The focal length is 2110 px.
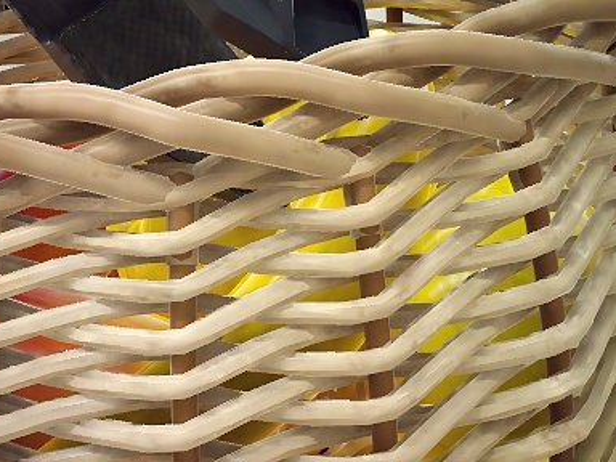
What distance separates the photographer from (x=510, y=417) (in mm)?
344

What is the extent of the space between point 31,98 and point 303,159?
0.135ft

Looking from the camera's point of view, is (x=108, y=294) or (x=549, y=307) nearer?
(x=108, y=294)

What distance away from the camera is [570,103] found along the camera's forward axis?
1.134 feet

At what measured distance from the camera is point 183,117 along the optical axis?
30.6 centimetres

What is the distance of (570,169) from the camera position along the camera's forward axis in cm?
34.1

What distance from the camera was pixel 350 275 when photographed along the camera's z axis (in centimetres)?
32.0

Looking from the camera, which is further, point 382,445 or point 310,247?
point 310,247

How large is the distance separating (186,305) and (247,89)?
1.32 inches

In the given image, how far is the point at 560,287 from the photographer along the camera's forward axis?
33.9cm

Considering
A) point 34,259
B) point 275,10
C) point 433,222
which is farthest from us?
point 34,259

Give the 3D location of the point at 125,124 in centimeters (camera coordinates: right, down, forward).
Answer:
(-2.6, -1.6, 30.7)

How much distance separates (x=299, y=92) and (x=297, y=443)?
54mm

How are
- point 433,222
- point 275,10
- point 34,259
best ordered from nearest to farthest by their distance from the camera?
point 433,222
point 275,10
point 34,259

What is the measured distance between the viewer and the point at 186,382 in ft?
1.034

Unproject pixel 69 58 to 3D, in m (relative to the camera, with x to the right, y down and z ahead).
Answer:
(-0.045, -0.032, 0.396)

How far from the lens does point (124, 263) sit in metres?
0.317

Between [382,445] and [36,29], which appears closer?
[382,445]

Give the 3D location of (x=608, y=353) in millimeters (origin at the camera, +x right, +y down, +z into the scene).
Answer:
(51, 21, 359)

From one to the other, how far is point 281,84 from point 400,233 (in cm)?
3.0

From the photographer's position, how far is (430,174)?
1.069 feet

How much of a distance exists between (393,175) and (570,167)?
0.107 ft

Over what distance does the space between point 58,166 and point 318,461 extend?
0.062 metres
